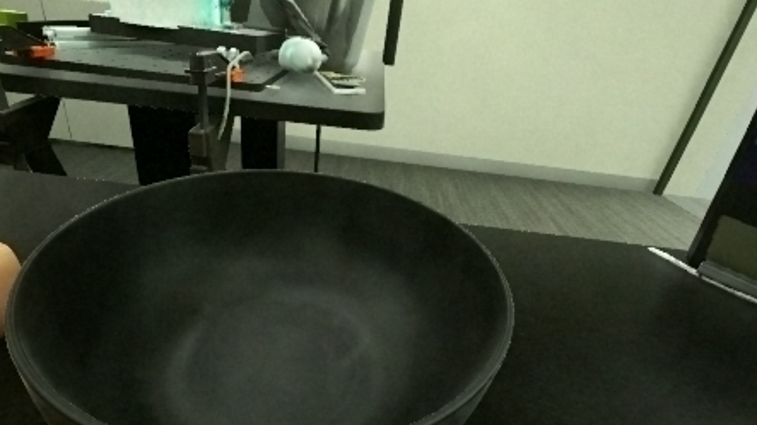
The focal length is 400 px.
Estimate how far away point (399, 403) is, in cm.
16.2
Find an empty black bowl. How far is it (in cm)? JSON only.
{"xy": [269, 366], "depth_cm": 17.9}
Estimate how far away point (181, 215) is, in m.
0.203
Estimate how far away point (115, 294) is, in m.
0.170
